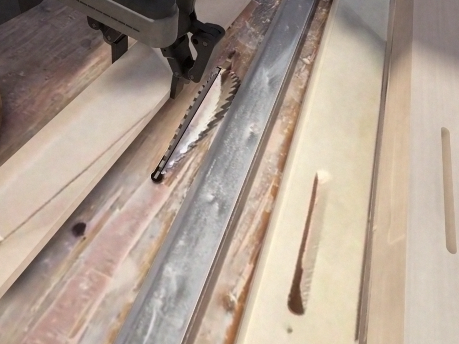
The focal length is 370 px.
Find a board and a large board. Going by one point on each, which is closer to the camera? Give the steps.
Board: at (51, 177), depth: about 32.0 cm
Large board: at (324, 173), depth: about 37.3 cm
Compare the depths: 32.0 < 37.3
Closer: board
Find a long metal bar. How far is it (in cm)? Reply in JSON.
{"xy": [213, 198], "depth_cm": 37.5}
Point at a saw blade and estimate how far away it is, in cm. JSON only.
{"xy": [191, 111], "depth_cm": 40.6}
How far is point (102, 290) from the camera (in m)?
0.308
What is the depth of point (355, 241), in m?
0.338
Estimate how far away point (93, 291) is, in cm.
30.6
